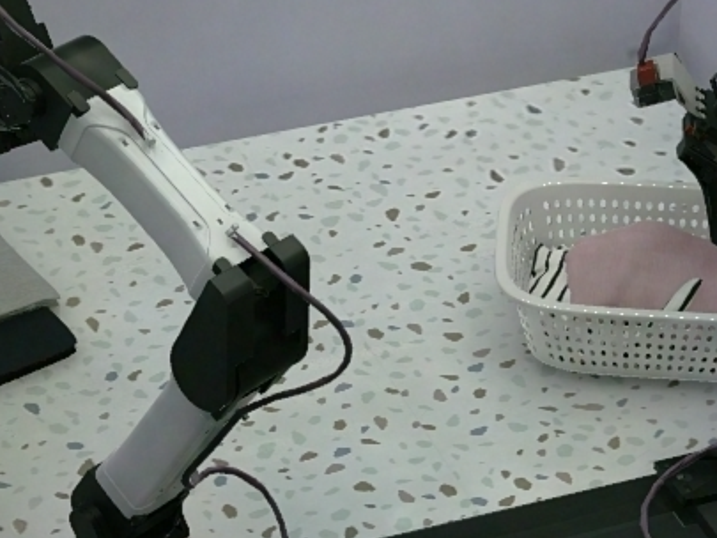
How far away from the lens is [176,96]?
3239 mm

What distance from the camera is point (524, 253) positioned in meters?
3.01

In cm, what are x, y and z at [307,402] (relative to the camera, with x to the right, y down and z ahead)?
(-4.9, 12.9, 287.8)

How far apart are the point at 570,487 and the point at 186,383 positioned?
578 millimetres

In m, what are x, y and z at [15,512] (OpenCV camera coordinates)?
(-0.313, 0.222, 2.731)

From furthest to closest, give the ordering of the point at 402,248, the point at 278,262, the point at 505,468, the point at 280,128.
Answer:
the point at 280,128, the point at 402,248, the point at 505,468, the point at 278,262

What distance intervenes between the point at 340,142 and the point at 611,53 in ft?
1.18

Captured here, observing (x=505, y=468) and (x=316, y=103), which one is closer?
(x=505, y=468)

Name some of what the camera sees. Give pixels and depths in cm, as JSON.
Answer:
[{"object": "white plastic laundry basket", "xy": [547, 192], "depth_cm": 302.1}]

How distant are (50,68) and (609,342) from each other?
77.6cm

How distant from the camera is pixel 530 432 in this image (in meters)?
2.85

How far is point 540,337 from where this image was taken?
2.90 metres

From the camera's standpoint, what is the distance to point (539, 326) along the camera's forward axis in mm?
2885

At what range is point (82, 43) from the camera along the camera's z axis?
234.1 cm

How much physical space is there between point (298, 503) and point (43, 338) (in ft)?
1.13

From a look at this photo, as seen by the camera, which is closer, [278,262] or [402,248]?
[278,262]

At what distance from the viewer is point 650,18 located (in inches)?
134.93

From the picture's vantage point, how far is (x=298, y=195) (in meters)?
3.19
